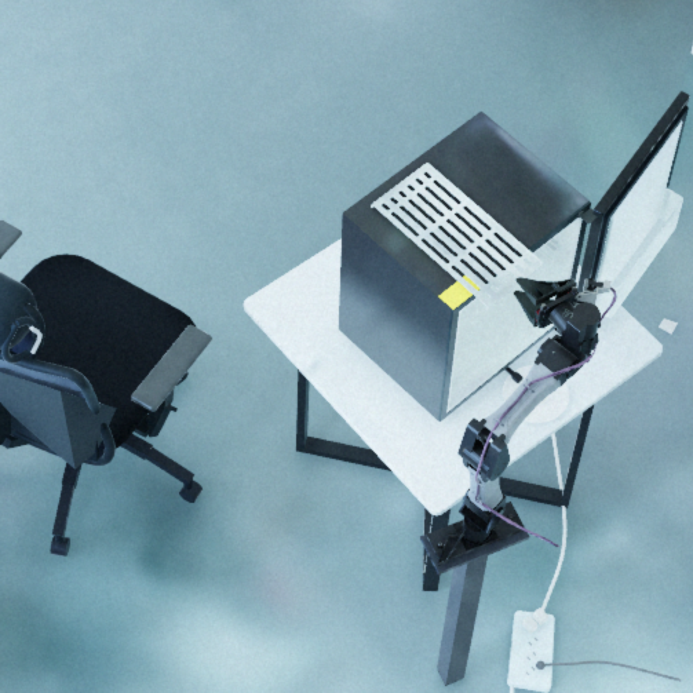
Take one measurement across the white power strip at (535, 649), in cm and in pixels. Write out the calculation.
True size ~ 10.5 cm
Edges: (511, 647), (552, 651)
Size in the image = sqrt((552 - 511)**2 + (651 - 647)**2) = 41 px
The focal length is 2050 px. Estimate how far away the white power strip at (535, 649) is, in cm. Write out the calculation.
Depth = focal length * true size / size in the image = 2050 * 10.5 / 41 = 525.0 cm
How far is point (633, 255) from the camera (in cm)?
496.2
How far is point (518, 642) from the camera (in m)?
5.213
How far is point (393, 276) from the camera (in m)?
4.449
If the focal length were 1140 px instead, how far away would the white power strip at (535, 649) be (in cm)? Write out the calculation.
Depth = focal length * true size / size in the image = 1140 * 10.5 / 41 = 292.0 cm
